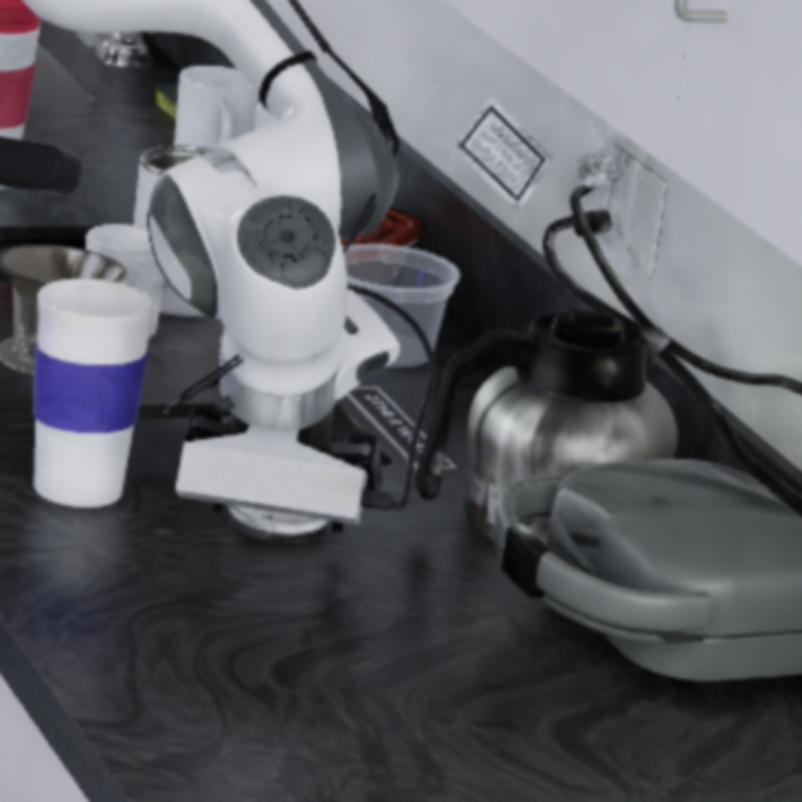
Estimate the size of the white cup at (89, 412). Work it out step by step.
Real span: about 17.6 cm
Edges: (85, 507), (96, 279)
Span in pixels = sqrt((96 - 85)^2 + (507 - 279)^2) = 228 px
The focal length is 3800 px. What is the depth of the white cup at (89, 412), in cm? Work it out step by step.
Depth = focal length * real span / span in pixels = 3800 * 17.6 / 228 = 293.3 cm
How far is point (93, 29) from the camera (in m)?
2.779
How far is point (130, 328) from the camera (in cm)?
285.4
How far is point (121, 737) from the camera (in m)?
2.553
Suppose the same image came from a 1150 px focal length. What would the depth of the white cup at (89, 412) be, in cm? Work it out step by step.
Depth = focal length * real span / span in pixels = 1150 * 17.6 / 228 = 88.8 cm
